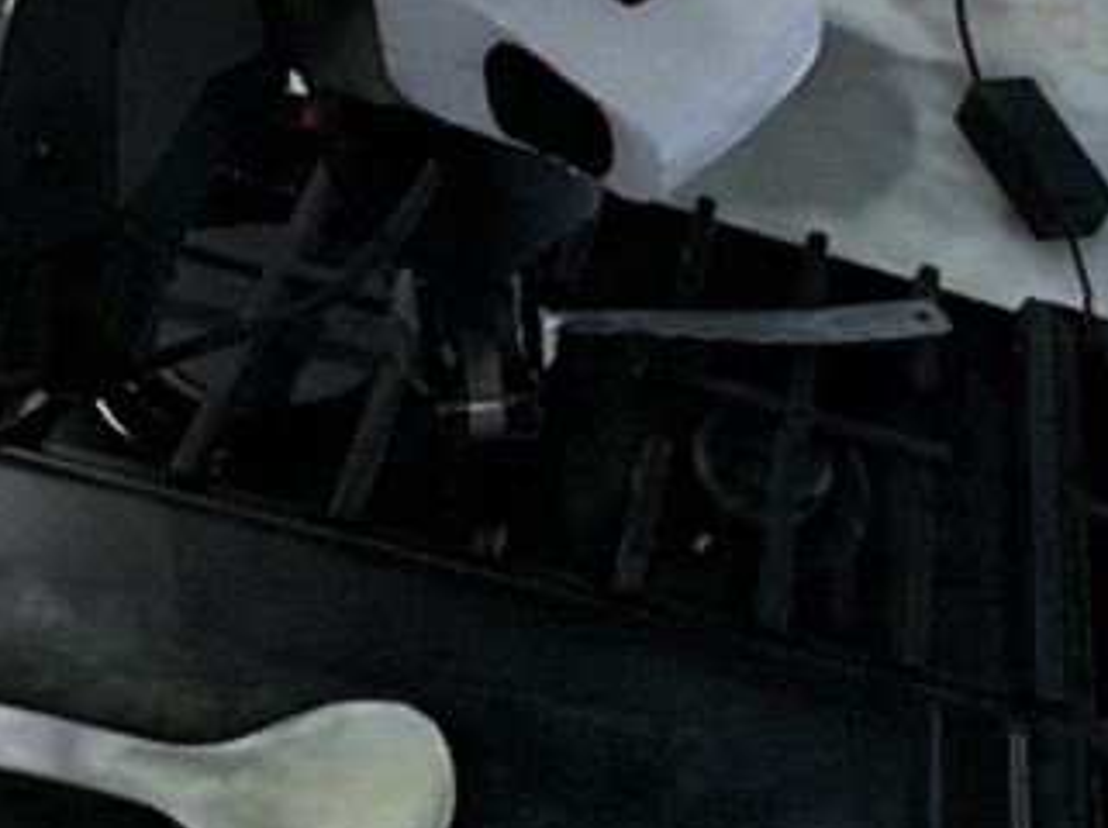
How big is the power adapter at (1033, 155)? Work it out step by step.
Physical size ≈ 11.9 cm
Opposite edges: (979, 79), (1090, 237)
Size in pixels = sqrt((1090 - 979)^2 + (237 - 79)^2) = 193 px
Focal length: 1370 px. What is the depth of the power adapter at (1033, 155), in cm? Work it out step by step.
Distance = focal length * physical size / size in pixels = 1370 * 11.9 / 193 = 84.5 cm
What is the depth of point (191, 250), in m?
0.582
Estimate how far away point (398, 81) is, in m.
0.290
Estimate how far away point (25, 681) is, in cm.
45.8
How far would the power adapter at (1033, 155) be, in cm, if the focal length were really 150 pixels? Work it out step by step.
Distance = focal length * physical size / size in pixels = 150 * 11.9 / 193 = 9.2 cm
